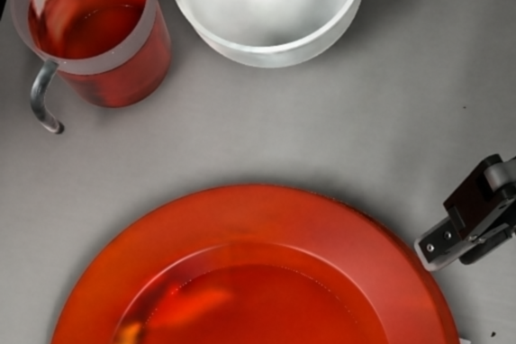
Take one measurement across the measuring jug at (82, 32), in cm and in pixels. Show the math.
Actual span ≈ 9.2 cm
Edges: (27, 44), (162, 16)
Apparent span = √((162 - 27)² + (44 - 16)²) = 138 px
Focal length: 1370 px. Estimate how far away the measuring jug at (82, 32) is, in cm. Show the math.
Distance from the camera = focal length × actual span / apparent span = 1370 × 9.2 / 138 = 91.3 cm
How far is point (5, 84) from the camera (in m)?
0.976
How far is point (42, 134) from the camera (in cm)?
96.2
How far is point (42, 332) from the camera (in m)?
0.924
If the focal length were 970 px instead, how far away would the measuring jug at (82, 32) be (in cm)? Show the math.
Distance from the camera = focal length × actual span / apparent span = 970 × 9.2 / 138 = 64.7 cm
